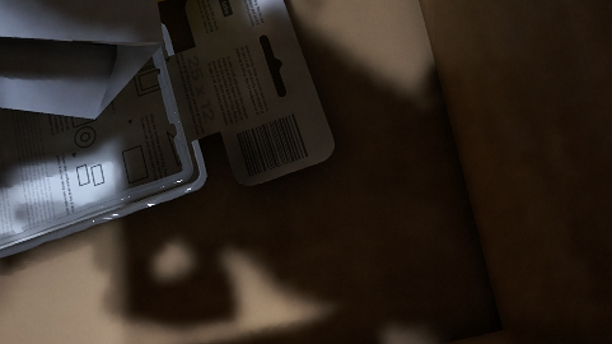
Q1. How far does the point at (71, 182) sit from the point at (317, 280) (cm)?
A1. 11.3

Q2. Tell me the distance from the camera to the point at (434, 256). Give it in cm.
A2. 20.5

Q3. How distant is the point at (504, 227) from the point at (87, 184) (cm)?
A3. 16.8

